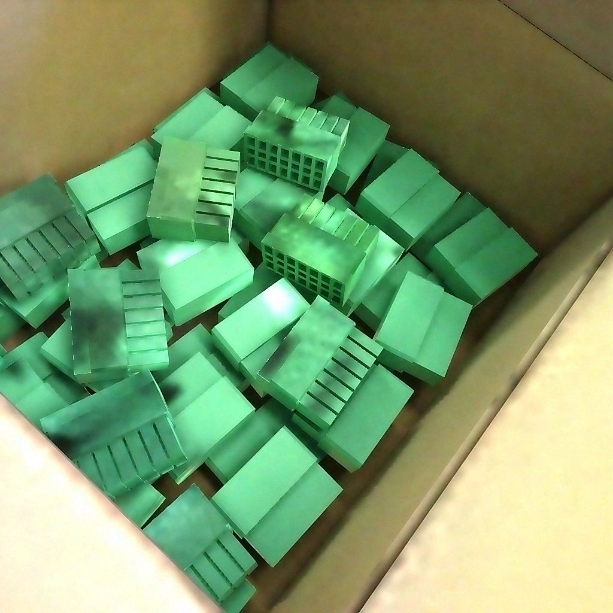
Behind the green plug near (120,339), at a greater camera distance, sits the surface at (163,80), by two inches.
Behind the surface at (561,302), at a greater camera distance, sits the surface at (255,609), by one inch.
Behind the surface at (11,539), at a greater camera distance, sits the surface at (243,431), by three inches.
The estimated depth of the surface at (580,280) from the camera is five inches.
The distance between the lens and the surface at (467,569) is three inches.
